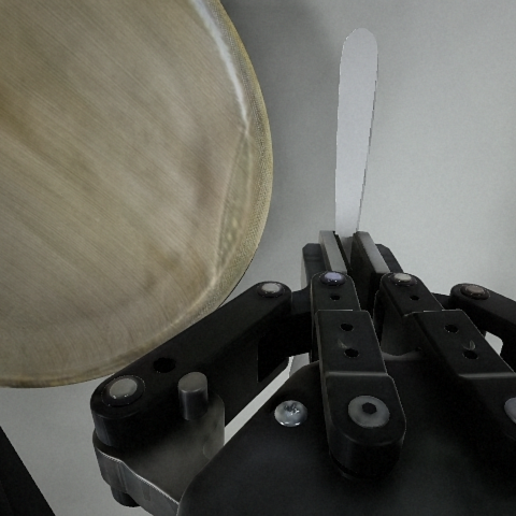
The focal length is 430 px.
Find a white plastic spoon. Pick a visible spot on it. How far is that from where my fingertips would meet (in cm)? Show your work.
Where the fingertips would meet: at (340, 252), depth ≈ 16.7 cm
White plastic spoon: at (354, 87), depth ≈ 14.0 cm
Ahead = object depth - fingertip depth = 14.0 - 16.7 = -2.7 cm
Right of the fingertips ≈ 0.1 cm
Down from the fingertips ≈ -5.4 cm
Straight-line distance = √(ahead² + right² + down²) = √((-2.7)² + 0.1² + (-5.4)²) = 6.0 cm
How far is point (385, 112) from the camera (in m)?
0.233
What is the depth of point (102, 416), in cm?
7.6
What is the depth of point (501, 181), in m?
0.252
